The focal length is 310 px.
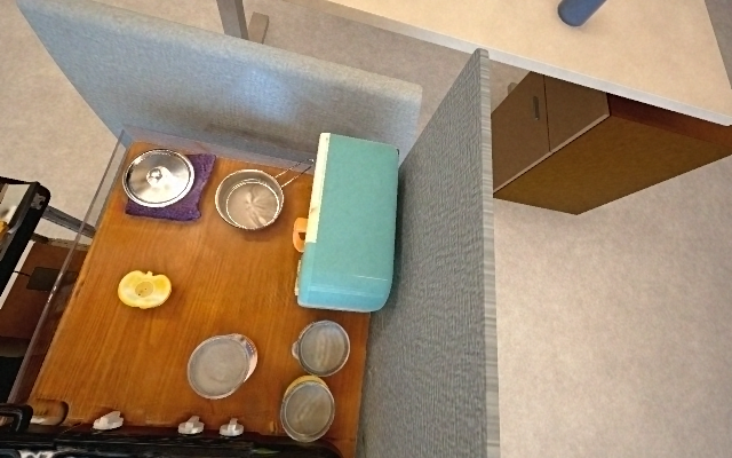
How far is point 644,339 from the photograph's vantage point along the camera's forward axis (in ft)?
4.558

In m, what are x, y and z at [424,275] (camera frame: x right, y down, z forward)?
(0.058, 0.046, 0.311)

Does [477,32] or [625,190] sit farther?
[625,190]

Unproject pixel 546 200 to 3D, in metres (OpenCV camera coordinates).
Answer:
(0.805, -0.125, 1.403)

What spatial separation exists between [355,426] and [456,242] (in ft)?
1.121

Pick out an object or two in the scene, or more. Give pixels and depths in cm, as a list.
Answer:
- yellow can (308, 407): 39.7 cm
- tomato sauce can (331, 353): 39.5 cm
- silver pot lid (167, 166): 48.0 cm
- purple cloth (206, 164): 49.8 cm

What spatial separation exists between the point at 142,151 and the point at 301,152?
26.2 centimetres

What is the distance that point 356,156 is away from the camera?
15.55 inches

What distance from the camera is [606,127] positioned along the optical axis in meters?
0.919

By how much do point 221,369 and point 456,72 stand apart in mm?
1701

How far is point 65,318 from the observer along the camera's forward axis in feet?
1.351

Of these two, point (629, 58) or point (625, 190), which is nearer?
point (629, 58)

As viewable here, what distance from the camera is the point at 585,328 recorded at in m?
1.345

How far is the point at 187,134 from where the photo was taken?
61.1 cm

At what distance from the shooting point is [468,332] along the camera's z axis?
0.216m

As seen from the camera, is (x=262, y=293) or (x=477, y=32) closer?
(x=262, y=293)

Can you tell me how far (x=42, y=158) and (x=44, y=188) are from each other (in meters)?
0.891

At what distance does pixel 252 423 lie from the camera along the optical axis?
1.381ft
